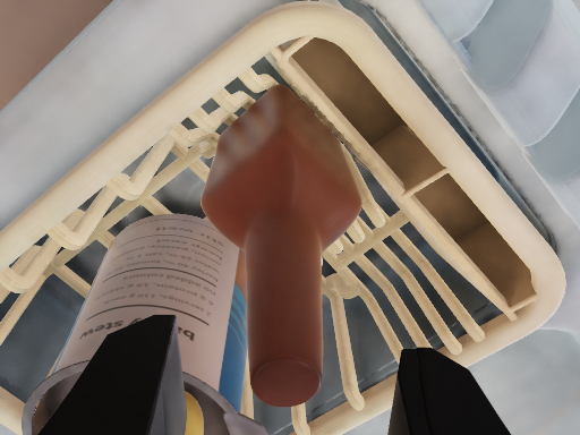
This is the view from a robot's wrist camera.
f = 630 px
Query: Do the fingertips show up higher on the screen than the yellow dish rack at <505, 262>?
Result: No
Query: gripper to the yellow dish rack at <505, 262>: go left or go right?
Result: Right
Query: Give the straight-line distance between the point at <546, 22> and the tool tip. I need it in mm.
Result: 99 millimetres
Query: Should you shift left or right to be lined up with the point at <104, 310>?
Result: Left
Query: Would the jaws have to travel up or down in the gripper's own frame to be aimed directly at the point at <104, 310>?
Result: Down
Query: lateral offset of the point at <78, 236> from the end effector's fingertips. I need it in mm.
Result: 63 millimetres to the left
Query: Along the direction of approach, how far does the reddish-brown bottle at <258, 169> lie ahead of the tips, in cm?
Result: 5.8 centimetres
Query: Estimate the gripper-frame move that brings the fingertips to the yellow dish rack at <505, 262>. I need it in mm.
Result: 73 millimetres to the right / 29 millimetres down / 87 millimetres forward
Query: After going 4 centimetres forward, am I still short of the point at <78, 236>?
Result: Yes
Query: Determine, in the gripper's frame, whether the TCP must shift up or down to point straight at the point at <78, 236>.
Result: Down
